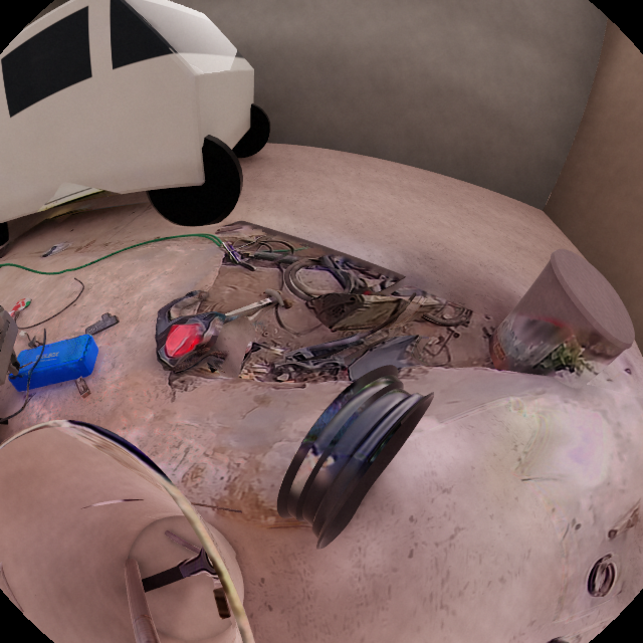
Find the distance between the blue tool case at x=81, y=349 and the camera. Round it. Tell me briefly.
Roughly 0.57 m from the viewpoint.
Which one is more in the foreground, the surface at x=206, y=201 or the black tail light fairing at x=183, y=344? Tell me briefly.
The black tail light fairing at x=183, y=344, I think.
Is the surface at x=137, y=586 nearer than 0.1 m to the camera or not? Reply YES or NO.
NO.
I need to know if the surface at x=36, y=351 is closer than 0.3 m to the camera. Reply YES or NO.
NO.
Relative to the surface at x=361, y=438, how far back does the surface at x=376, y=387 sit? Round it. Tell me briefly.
0.04 m more distance.
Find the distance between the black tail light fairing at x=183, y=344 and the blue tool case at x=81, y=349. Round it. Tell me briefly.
About 0.30 m apart.
